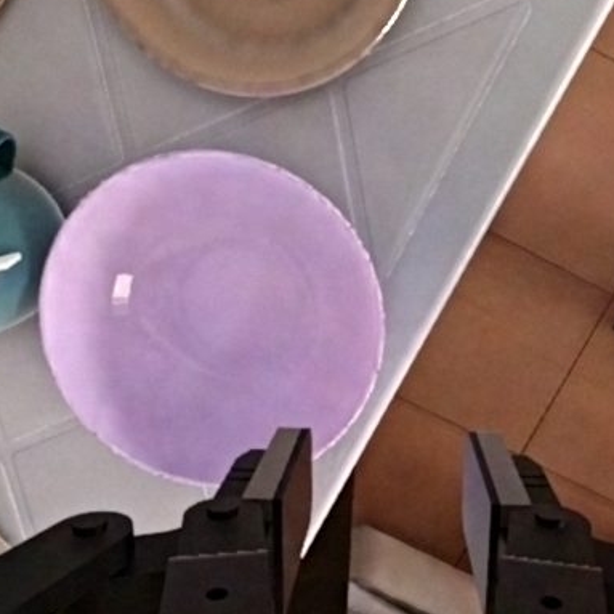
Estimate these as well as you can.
the purple bowl at (x=137, y=302) camera distance: 38.8 centimeters
viewer distance to the spot at (x=114, y=507): 43.0 centimeters
distance camera to the spot at (x=387, y=96): 36.9 centimeters
the spot at (x=135, y=483) or the spot at (x=385, y=85) in front: the spot at (x=385, y=85)
depth reading for the spot at (x=363, y=257): 31.9 centimeters
front-most of the spot at (x=504, y=348), the spot at (x=47, y=606): the spot at (x=47, y=606)
